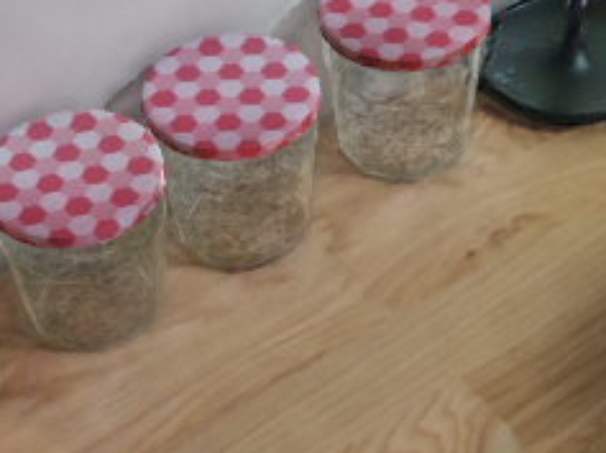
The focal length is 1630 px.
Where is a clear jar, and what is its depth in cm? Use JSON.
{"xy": [412, 111], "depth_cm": 84.1}
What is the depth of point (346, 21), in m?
0.833
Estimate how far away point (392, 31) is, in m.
0.825
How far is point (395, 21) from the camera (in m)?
0.830
